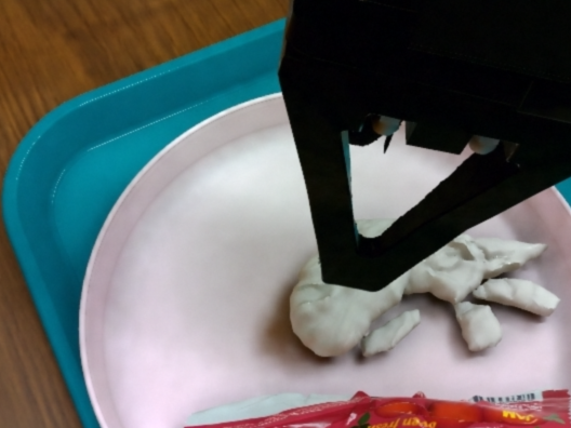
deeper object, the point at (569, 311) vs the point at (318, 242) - The point at (569, 311).
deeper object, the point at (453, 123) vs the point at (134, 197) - The point at (134, 197).
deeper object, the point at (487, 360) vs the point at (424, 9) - The point at (487, 360).
